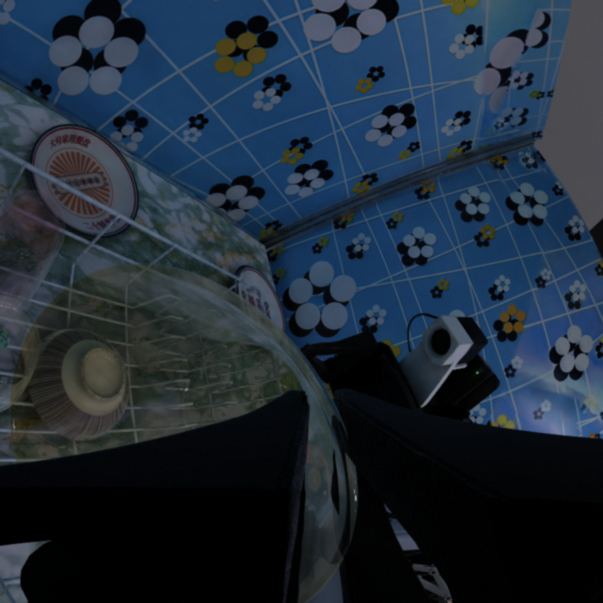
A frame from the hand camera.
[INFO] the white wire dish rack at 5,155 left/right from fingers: 236 mm to the left
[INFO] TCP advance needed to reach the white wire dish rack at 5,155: 94 mm
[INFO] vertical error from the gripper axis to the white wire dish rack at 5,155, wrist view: 127 mm up
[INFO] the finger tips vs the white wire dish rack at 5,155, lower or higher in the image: lower
